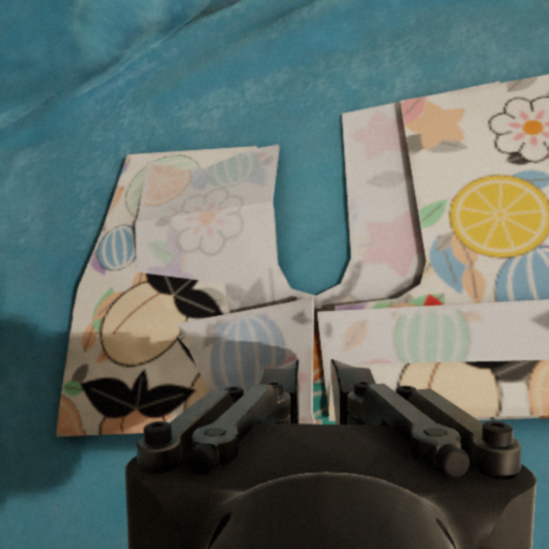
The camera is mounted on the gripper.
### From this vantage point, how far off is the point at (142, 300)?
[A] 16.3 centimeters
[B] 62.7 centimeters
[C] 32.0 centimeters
[C] 32.0 centimeters

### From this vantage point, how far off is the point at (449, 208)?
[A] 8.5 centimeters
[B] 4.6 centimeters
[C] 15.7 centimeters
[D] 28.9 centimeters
[D] 28.9 centimeters

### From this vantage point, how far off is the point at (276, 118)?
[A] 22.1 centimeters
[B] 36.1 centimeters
[B] 36.1 centimeters

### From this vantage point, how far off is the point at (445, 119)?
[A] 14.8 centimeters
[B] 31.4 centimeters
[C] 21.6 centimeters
[B] 31.4 centimeters

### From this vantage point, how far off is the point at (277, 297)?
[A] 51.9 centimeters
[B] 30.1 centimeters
[B] 30.1 centimeters

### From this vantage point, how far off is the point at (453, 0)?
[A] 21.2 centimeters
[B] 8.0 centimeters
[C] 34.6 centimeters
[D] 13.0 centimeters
[C] 34.6 centimeters

